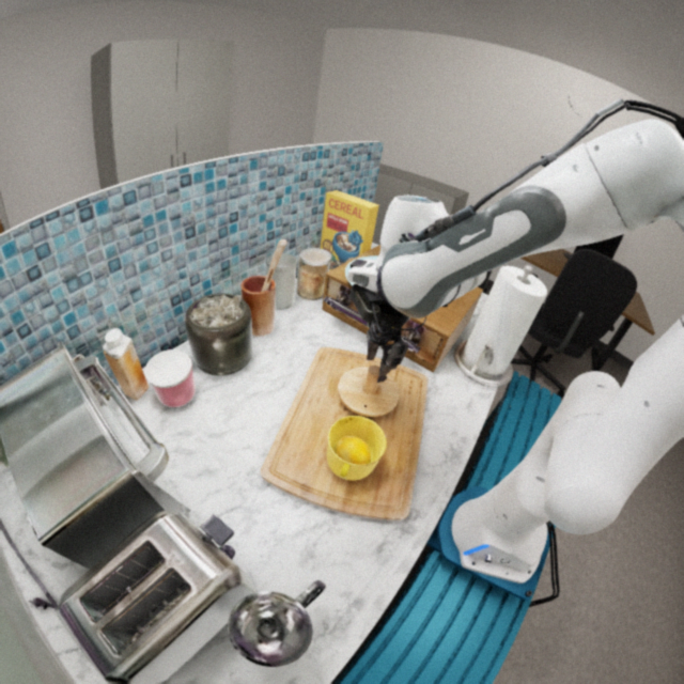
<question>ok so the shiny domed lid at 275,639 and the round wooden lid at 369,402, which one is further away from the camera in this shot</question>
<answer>The round wooden lid.</answer>
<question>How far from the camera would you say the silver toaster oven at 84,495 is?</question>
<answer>Approx. 31.7 cm.</answer>
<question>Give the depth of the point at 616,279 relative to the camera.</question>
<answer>Approx. 132.8 cm.</answer>
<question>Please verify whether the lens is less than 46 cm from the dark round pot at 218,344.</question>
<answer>No.</answer>
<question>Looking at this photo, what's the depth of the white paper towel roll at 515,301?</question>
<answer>Approx. 74.0 cm.</answer>
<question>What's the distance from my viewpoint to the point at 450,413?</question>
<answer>Approx. 79.6 cm.</answer>
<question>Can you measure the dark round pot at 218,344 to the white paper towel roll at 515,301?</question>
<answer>Approx. 71.1 cm.</answer>
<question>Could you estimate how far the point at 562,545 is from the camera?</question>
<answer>Approx. 126.2 cm.</answer>
